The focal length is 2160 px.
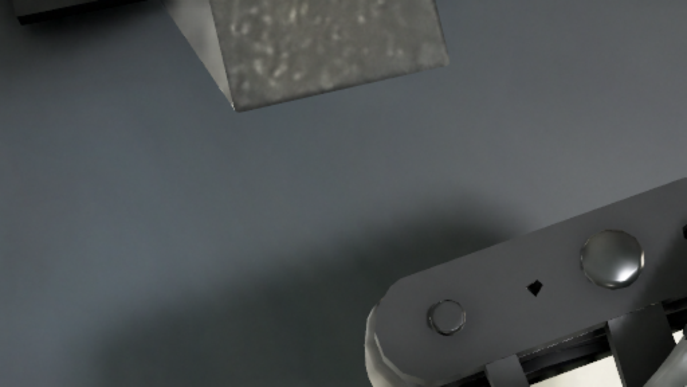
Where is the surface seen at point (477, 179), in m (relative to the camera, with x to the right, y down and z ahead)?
(0.043, -0.005, 0.703)

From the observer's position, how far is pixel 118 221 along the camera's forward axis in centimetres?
69.7

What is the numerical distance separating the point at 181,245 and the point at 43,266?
0.045 metres

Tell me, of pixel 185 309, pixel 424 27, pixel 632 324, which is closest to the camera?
pixel 424 27

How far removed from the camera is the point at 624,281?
1.674ft

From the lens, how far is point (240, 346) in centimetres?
69.3

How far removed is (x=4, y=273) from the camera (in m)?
0.693

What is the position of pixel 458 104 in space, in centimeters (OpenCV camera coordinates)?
(3.7, -2.9, 70.6)

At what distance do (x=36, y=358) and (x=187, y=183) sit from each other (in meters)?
0.074

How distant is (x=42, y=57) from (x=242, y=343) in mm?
113

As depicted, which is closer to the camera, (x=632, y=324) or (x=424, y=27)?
(x=424, y=27)

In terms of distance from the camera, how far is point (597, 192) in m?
0.704

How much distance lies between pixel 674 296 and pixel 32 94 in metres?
0.267

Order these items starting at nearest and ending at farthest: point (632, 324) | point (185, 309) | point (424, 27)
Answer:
point (424, 27), point (632, 324), point (185, 309)

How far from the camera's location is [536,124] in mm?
706

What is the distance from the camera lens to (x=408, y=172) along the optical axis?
0.703 metres

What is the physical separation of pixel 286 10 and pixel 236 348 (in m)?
0.417

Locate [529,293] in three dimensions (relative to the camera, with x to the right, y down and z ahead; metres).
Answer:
(0.044, 0.024, 0.512)

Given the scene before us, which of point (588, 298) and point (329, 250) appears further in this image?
point (329, 250)

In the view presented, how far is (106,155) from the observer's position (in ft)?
2.295

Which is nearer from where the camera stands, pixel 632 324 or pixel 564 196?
pixel 632 324

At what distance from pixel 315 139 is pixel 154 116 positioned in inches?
2.08

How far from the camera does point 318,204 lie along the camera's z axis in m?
0.700
